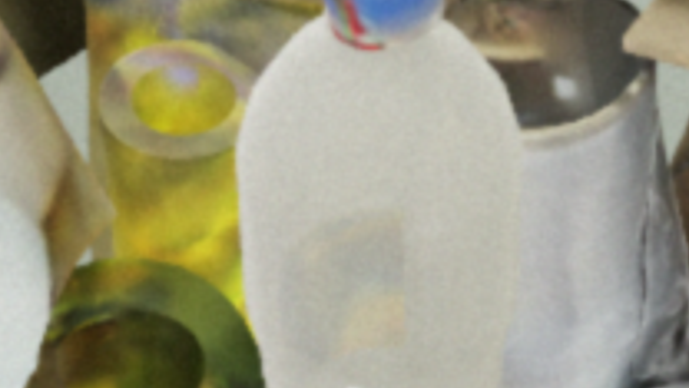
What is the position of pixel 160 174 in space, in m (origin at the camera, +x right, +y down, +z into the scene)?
(-0.056, -0.006, 0.833)

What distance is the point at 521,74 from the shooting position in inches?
34.65

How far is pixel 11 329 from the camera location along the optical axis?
79.1 centimetres

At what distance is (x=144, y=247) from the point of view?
858 millimetres

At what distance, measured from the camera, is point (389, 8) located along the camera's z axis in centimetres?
68.5

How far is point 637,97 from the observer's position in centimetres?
82.0

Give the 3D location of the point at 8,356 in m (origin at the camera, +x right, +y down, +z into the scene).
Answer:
(-0.097, 0.047, 0.791)

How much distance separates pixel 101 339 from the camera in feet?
2.794

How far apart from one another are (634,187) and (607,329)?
0.054 meters

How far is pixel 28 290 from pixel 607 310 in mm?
189

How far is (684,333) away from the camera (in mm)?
901

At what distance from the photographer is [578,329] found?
865 mm
